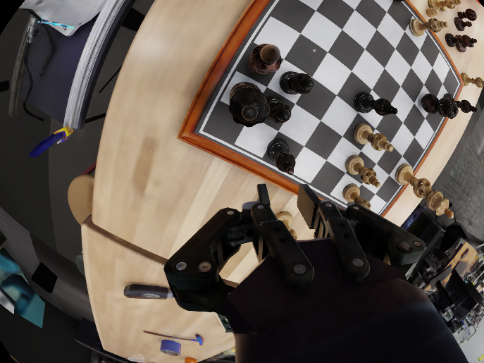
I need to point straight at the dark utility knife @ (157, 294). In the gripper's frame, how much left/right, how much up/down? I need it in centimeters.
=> left: 24.0 centimeters, down: 31.4 centimeters
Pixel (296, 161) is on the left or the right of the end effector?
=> right
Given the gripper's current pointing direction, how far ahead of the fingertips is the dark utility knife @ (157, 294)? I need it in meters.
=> about 0.119 meters
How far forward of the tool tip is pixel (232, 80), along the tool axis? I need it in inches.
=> about 3.4 inches
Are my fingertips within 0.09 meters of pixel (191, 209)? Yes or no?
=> no
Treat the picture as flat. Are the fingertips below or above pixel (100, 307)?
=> above
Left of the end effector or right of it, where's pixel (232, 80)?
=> left
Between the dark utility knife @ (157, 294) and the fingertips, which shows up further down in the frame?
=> the dark utility knife @ (157, 294)
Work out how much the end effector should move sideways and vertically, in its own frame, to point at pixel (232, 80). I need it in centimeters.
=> left: 4.3 centimeters, up: 10.1 centimeters
